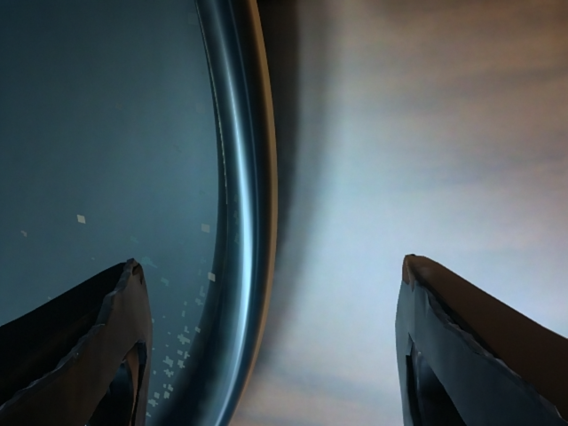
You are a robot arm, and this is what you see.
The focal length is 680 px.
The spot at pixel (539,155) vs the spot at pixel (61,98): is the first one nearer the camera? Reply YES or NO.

YES

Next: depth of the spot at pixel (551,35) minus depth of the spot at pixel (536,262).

-0.9 inches

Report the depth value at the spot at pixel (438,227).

5.7 inches

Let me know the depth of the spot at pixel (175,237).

6.4 inches

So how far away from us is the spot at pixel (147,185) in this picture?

6.2 inches

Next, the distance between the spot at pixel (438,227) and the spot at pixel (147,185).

2.6 inches

